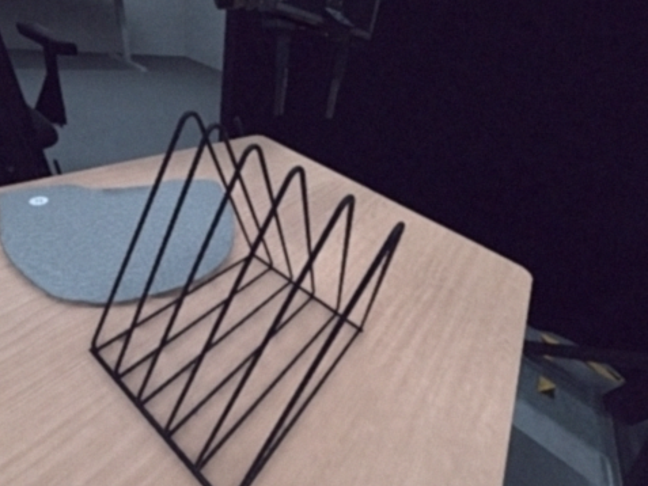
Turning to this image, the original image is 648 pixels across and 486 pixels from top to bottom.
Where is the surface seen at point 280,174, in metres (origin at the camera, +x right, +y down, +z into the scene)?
(-0.091, -0.128, 0.549)

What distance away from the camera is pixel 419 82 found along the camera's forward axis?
1615 millimetres

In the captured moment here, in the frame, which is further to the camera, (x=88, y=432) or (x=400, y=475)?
(x=400, y=475)

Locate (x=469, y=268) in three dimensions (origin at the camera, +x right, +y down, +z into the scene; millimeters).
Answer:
(208, 39, 467)

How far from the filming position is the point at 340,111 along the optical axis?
184.7cm

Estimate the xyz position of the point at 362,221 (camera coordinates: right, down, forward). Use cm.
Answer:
(5.3, -3.3, 49.1)

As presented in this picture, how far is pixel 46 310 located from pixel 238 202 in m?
0.268

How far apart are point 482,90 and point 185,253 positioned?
1.667 meters

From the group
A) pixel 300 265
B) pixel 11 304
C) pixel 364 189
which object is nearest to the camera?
pixel 11 304

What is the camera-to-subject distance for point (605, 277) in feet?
4.410

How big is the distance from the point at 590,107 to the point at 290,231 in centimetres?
145.7

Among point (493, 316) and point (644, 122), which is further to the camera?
point (644, 122)

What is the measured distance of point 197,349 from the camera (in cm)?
23.9

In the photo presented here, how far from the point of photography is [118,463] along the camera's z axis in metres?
0.165

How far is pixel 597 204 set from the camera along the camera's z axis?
130.3cm

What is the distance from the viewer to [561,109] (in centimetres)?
135.1

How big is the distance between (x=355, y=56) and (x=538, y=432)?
1877 mm

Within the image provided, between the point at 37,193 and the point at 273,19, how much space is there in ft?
1.178

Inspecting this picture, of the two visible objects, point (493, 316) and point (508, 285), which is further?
point (508, 285)

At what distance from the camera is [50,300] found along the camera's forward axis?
0.231 meters

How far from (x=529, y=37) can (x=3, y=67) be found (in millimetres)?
1798

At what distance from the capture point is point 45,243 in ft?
0.885

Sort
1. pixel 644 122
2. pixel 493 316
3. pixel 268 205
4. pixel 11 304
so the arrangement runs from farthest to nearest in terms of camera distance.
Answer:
pixel 644 122 → pixel 268 205 → pixel 493 316 → pixel 11 304
